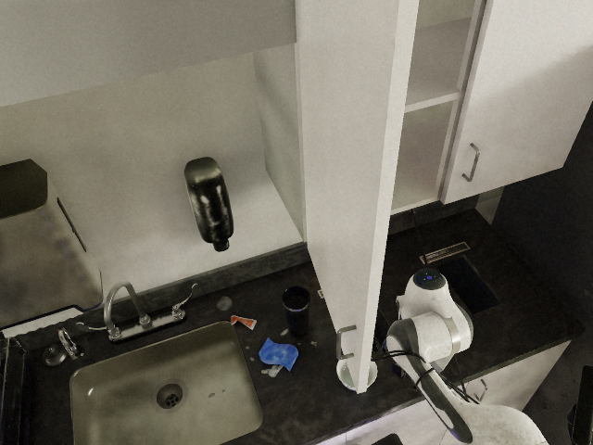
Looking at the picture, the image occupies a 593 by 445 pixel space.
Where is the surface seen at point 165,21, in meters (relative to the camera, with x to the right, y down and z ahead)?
(-0.198, -0.303, 0.734)

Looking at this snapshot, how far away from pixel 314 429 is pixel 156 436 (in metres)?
0.519

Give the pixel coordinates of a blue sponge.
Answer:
[286,350]

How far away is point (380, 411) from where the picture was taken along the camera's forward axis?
139.2 cm

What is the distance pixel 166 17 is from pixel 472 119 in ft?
2.362

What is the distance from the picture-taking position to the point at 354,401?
1.414 meters

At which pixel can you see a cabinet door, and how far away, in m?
(372, 44), 0.490 m

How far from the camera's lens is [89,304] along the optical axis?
1279mm

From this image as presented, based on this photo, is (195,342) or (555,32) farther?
(195,342)

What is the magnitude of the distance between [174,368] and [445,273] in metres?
1.054

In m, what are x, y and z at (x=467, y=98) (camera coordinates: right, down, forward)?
(0.381, -0.276, 1.081)

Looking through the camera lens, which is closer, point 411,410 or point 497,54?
point 497,54

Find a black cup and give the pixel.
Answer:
[296, 310]

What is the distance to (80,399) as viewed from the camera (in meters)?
1.544

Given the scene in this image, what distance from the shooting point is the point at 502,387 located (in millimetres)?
1678

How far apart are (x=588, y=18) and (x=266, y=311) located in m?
1.200

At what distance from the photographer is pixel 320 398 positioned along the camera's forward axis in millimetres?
1426

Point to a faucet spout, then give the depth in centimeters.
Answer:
(107, 313), 134.1 centimeters

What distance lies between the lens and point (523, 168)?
1324mm

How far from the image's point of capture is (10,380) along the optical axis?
135.7 cm

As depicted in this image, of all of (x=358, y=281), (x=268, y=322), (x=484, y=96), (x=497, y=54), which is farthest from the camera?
(x=268, y=322)
